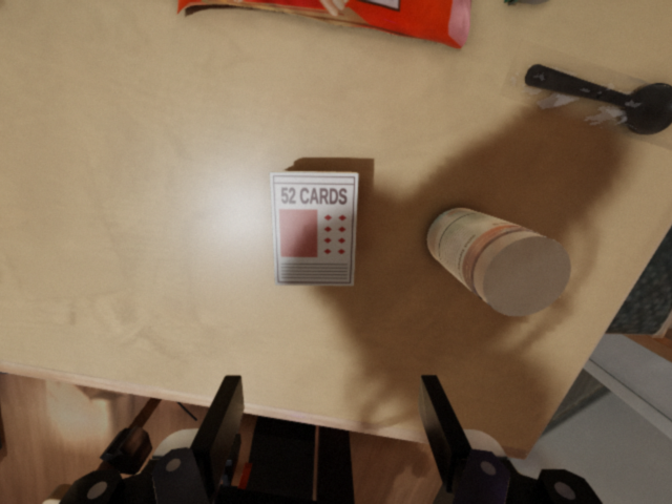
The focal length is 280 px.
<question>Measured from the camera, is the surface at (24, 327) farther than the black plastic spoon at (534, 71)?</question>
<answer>yes</answer>
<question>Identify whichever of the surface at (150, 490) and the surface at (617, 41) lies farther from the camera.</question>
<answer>The surface at (617, 41), I'd say.</answer>
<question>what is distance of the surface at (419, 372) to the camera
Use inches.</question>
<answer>I'd say 12.9 inches.</answer>
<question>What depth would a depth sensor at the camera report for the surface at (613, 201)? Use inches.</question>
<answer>That's 10.7 inches.</answer>
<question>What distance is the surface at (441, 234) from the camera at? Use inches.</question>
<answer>That's 9.5 inches.</answer>
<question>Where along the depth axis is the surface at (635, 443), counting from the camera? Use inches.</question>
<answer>I'd say 44.5 inches.</answer>
